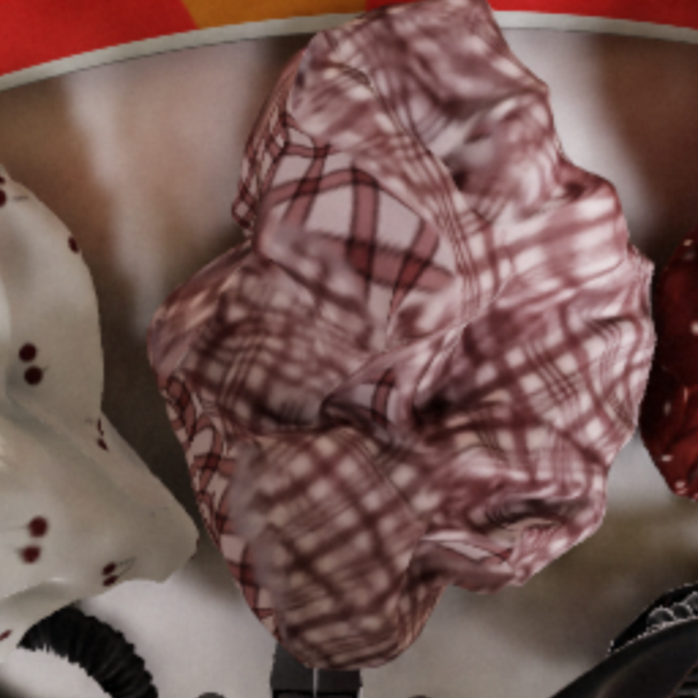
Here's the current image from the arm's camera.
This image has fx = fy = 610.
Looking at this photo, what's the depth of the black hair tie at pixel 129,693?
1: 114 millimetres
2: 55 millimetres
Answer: 1: 114 millimetres
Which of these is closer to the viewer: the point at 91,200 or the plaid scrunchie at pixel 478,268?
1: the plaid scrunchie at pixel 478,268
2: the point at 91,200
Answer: 1: the plaid scrunchie at pixel 478,268
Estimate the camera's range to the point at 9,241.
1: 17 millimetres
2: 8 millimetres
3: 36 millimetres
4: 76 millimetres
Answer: 4: 76 millimetres
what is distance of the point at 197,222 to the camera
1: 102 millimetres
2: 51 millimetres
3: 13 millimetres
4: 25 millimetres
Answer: 1: 102 millimetres
